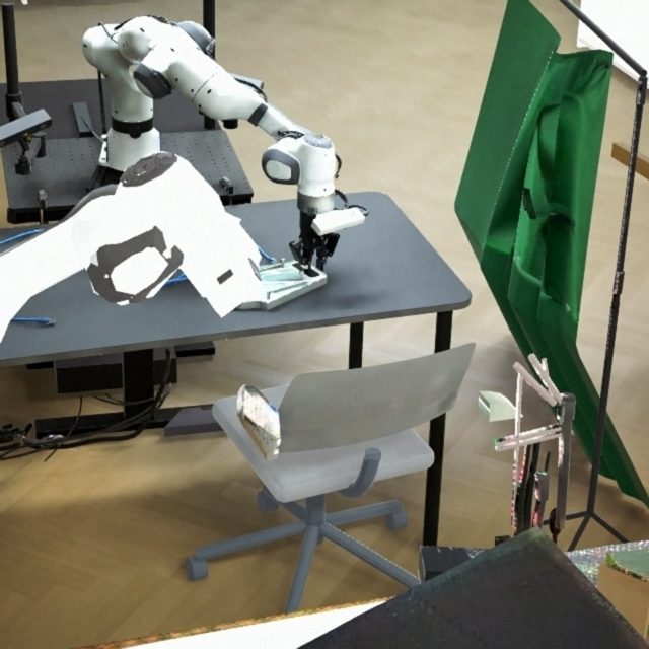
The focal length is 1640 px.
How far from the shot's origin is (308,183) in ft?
12.774

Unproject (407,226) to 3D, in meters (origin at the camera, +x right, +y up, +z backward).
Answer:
(0.217, 0.257, -4.318)

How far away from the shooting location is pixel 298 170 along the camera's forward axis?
153.10 inches

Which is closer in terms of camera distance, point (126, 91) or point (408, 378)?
point (408, 378)

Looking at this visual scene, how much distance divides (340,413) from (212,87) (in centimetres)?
86.8

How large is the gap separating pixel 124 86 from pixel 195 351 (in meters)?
1.097

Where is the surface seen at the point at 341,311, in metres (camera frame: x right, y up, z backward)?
(0.040, 0.030, -3.882)

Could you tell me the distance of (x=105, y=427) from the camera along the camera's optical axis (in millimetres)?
4739

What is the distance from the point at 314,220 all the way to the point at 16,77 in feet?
4.105

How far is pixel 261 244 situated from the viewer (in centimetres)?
419.6

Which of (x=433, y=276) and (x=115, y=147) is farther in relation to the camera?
(x=115, y=147)

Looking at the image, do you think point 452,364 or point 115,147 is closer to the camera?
point 452,364

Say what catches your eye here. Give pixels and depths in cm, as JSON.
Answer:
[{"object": "gray chair", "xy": [372, 419], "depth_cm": 367.3}]

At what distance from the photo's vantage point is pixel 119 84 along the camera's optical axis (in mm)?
4331

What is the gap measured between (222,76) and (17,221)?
0.765 meters

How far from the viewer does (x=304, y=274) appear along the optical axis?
13.135ft

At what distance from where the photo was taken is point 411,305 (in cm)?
391.9

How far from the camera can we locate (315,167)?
3868mm
